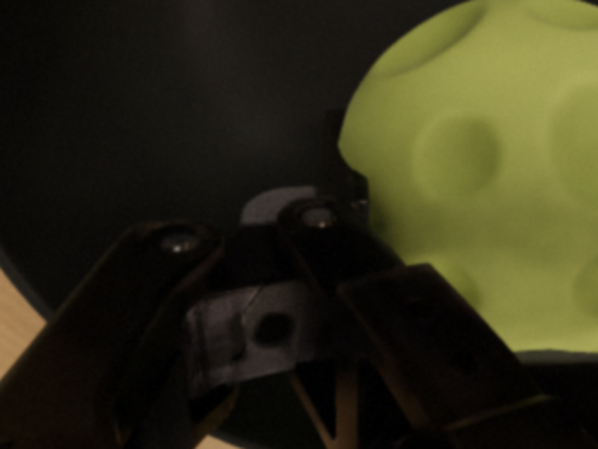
**Question:** How far from the point at (x=68, y=226) is the point at (x=215, y=49)? Use cm. Digits only.
**Answer:** 5.3

**Question:** If you measured from the camera, would the point at (x=201, y=285) or the point at (x=68, y=226) be closer?
**Answer:** point at (x=201, y=285)

**Question:** Compute the depth of the point at (x=23, y=77) in camera coordinates. Use cm. Digits only.
**Answer:** 14.5

